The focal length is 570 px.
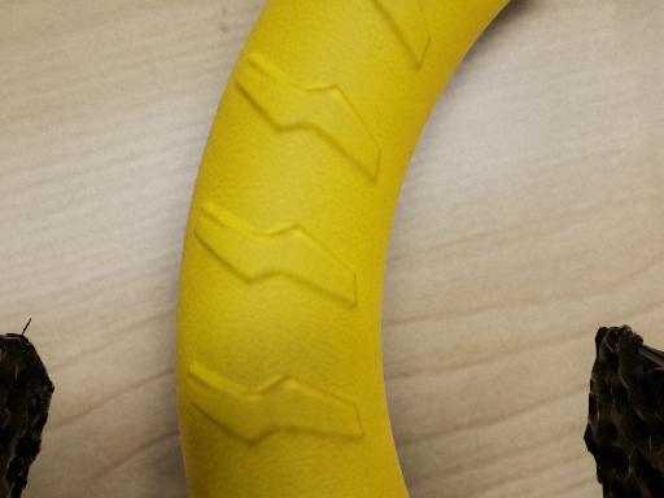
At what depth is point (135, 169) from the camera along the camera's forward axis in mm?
138

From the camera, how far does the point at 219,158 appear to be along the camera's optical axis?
102 millimetres

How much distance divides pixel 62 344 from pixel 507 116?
12.0 centimetres

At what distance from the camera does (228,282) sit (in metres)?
0.096

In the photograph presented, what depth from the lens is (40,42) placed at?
0.460 ft

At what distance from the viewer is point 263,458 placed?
0.305 ft

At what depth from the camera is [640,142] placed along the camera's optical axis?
140mm

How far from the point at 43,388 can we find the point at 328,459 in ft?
0.155

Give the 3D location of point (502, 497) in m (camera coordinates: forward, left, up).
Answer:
(0.132, -0.040, -0.058)

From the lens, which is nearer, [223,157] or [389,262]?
[223,157]

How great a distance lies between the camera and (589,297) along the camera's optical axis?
136 millimetres

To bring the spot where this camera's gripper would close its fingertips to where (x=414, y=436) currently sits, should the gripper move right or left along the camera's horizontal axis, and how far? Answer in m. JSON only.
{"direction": "right", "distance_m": 0.022}

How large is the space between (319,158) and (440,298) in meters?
0.055

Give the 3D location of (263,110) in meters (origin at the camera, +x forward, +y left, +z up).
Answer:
(0.098, 0.012, 0.024)

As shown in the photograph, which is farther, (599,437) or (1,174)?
(1,174)

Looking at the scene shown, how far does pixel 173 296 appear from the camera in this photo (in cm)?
13.5

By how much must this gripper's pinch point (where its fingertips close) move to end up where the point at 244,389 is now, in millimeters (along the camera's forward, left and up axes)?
(4, 11, -5)

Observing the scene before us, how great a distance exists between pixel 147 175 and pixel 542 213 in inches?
3.78

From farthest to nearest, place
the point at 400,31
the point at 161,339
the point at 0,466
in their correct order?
the point at 161,339 → the point at 400,31 → the point at 0,466

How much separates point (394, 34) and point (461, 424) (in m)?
0.088

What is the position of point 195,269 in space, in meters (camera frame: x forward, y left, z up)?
(0.101, 0.024, -0.004)

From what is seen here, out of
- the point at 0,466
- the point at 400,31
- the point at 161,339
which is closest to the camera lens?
the point at 0,466

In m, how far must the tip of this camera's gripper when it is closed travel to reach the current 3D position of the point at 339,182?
0.031

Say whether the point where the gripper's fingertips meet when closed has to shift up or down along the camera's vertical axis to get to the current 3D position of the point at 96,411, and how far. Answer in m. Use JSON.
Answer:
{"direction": "down", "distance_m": 0.019}

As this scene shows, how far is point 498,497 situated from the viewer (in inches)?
5.21

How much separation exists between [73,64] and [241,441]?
102mm
